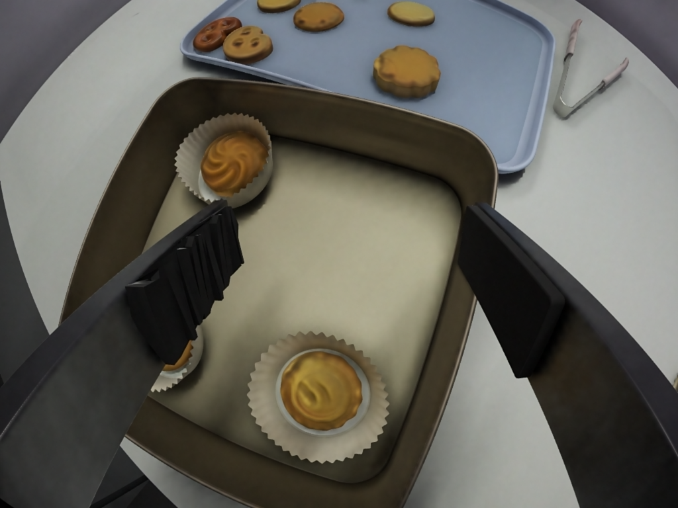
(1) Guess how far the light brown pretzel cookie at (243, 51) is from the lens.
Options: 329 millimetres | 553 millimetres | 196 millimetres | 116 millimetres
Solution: 196 millimetres
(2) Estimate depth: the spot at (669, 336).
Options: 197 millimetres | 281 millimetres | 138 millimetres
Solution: 138 millimetres
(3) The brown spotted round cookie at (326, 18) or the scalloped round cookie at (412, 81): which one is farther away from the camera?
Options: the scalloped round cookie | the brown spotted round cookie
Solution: the brown spotted round cookie
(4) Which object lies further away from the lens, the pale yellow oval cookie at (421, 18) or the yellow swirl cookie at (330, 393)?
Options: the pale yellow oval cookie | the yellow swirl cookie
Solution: the pale yellow oval cookie
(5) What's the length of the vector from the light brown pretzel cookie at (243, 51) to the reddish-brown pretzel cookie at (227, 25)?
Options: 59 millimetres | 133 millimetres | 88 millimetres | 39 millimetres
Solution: 59 millimetres
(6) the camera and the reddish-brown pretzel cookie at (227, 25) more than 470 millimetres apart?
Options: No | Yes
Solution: No
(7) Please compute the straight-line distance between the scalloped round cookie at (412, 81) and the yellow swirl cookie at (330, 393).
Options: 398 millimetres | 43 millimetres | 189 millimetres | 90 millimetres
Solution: 189 millimetres
